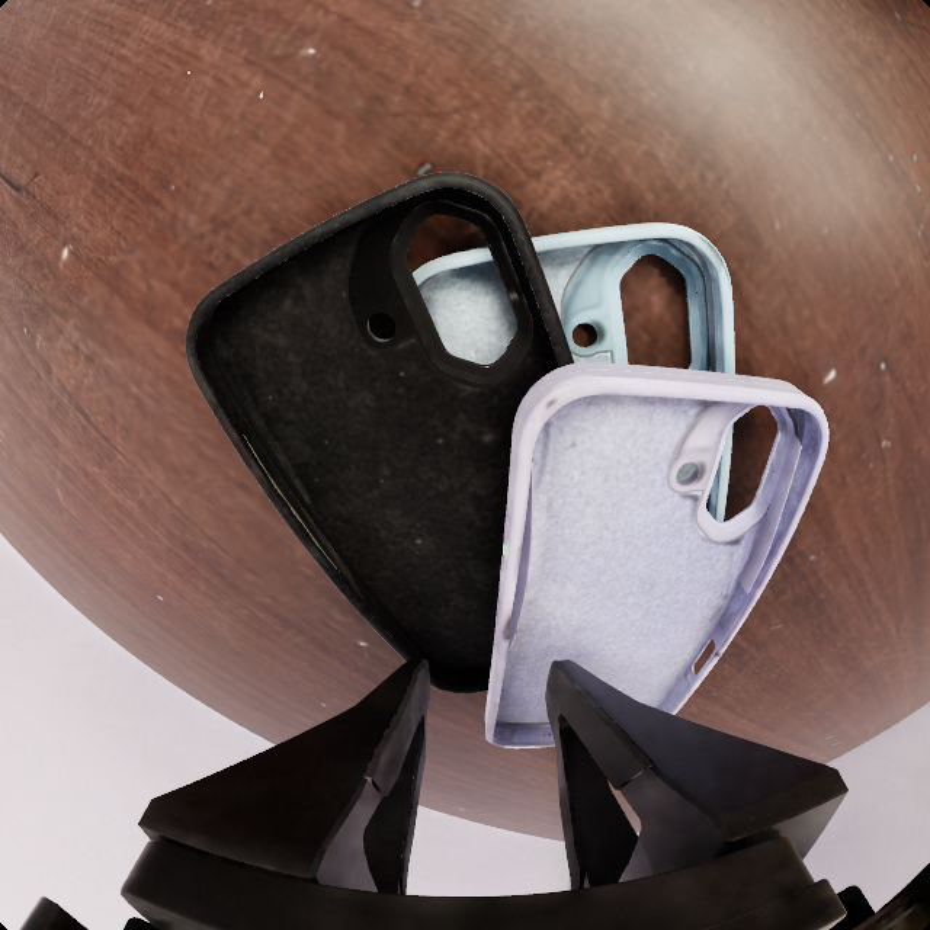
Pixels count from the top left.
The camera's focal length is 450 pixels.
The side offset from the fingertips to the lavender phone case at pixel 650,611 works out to 48 mm to the right.
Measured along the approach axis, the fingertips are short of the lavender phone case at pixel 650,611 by 16 mm.
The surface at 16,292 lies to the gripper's left.
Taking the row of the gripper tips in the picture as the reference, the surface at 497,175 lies above it.
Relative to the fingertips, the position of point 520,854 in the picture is lower.
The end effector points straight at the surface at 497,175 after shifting 1 mm to the right and 123 mm up.
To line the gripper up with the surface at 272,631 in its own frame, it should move 98 mm to the left and 40 mm down.
